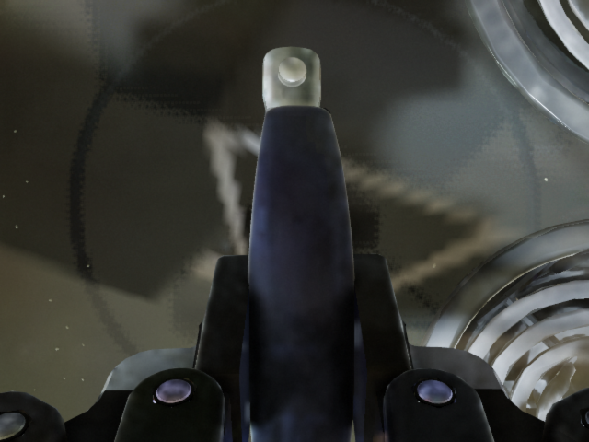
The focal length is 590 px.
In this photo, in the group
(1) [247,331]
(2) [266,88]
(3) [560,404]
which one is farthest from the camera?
(2) [266,88]

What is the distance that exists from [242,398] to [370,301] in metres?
0.026

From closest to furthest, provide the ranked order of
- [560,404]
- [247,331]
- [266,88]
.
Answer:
[560,404]
[247,331]
[266,88]

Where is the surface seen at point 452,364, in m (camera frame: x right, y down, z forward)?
(0.023, 0.021, 0.086)

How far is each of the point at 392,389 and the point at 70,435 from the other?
0.131ft

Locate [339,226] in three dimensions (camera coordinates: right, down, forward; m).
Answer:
(0.008, 0.001, 0.102)

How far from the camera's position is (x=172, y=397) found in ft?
0.232

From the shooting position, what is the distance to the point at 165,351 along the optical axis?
0.291 ft

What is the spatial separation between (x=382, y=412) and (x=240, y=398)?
0.020 m

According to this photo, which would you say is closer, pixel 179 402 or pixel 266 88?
pixel 179 402

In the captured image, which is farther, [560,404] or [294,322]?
[294,322]

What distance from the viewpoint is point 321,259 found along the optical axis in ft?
0.325

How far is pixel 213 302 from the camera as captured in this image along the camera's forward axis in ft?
0.316

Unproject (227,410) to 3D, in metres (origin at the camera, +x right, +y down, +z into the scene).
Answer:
(-0.009, 0.025, 0.078)

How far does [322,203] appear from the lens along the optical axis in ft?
0.336

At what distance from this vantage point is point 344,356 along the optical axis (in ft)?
0.323

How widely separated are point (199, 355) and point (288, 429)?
2.4 cm

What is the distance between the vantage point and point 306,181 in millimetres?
104

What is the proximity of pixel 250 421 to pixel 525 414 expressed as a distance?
0.046 meters

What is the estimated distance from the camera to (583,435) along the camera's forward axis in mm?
65

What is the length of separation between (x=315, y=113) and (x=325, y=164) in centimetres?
1.4

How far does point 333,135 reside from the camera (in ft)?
0.366

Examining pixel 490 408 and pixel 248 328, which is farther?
pixel 248 328
